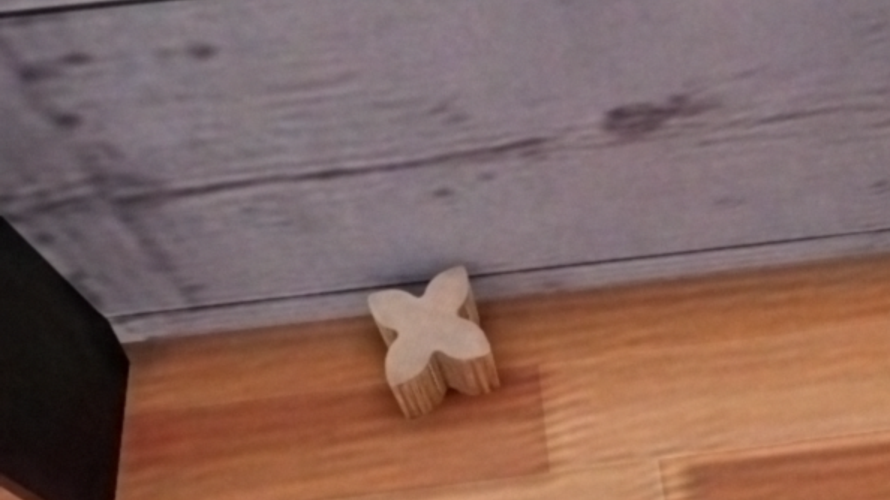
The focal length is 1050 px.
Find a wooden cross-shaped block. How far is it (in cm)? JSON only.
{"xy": [433, 339], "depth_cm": 23.8}
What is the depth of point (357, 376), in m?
0.261
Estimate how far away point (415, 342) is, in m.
0.238
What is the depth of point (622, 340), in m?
0.264
